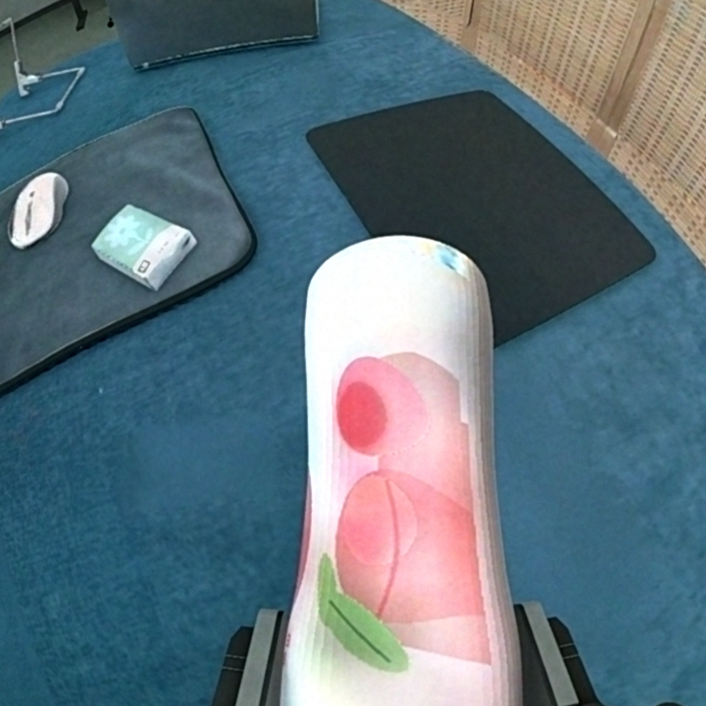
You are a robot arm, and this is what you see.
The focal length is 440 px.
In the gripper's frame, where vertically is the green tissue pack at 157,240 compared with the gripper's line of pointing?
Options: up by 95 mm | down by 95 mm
up by 95 mm
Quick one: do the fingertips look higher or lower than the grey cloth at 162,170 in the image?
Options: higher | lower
lower
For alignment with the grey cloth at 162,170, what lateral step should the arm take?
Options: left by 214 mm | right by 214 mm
left by 214 mm
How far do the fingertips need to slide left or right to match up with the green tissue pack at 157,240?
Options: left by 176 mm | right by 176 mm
left by 176 mm
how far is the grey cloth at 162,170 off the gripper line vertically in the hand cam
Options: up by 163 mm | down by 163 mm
up by 163 mm
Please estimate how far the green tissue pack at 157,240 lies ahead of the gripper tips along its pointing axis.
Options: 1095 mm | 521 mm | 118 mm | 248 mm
248 mm
